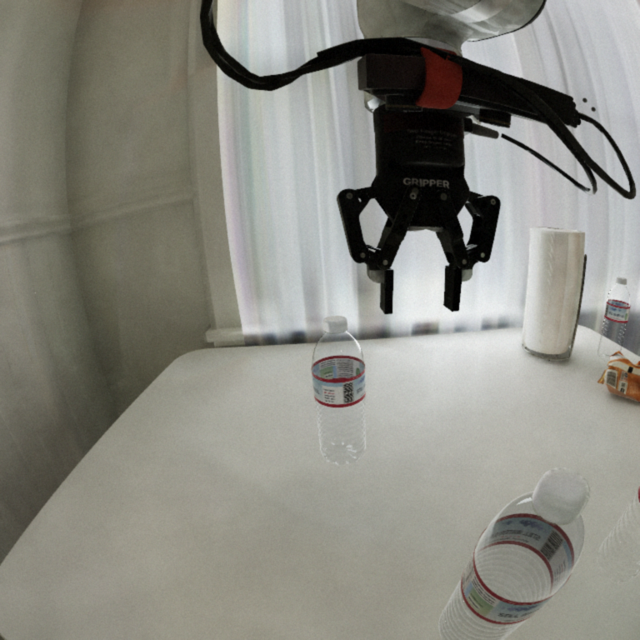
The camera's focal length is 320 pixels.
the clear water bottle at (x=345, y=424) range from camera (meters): 0.364
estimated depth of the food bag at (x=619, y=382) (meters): 0.399
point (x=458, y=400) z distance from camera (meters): 0.504
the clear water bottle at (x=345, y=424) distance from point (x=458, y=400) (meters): 0.253
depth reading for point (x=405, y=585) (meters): 0.215
